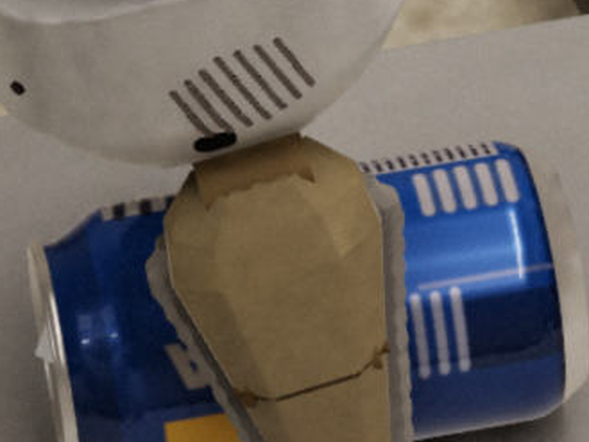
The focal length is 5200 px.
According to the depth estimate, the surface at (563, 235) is 118.3 cm from the camera.
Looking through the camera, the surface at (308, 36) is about 107.8 cm away.
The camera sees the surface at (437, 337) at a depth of 117.6 cm.
